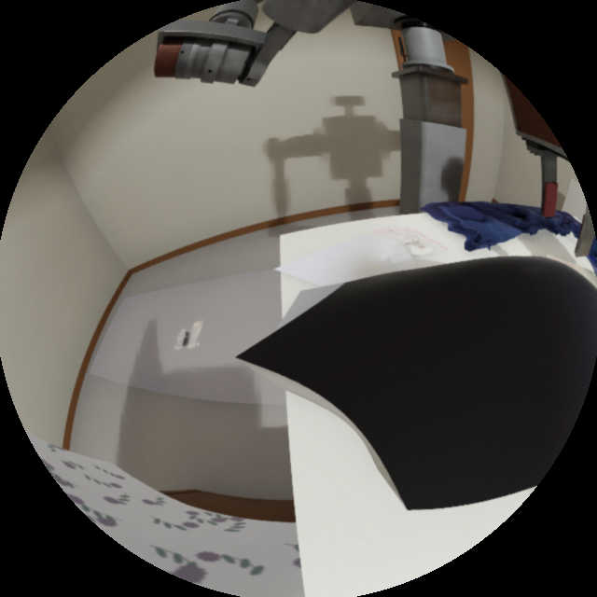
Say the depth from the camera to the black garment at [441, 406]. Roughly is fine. 5 centimeters.
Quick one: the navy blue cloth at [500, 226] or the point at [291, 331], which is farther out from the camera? The navy blue cloth at [500, 226].
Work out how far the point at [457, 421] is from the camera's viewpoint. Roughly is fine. 4 centimeters.
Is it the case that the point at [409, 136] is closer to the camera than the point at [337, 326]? No.
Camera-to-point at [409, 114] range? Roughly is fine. 33 centimeters.
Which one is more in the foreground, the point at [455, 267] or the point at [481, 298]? The point at [481, 298].
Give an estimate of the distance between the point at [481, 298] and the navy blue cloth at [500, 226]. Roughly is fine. 29 centimeters.
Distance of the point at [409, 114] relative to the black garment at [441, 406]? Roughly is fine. 62 centimeters.
